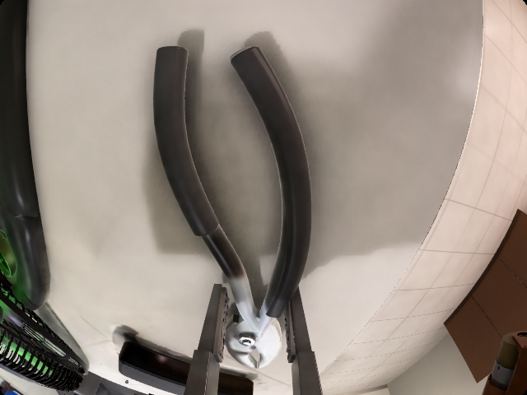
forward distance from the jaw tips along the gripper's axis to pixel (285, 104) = 9 millimeters.
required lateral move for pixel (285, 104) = Right.
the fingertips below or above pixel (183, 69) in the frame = Below.
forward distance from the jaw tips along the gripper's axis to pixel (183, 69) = 15 millimeters.
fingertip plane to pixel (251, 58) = 11 millimeters.
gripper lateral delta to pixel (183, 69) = Left: 25 millimeters.
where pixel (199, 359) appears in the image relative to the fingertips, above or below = Below.
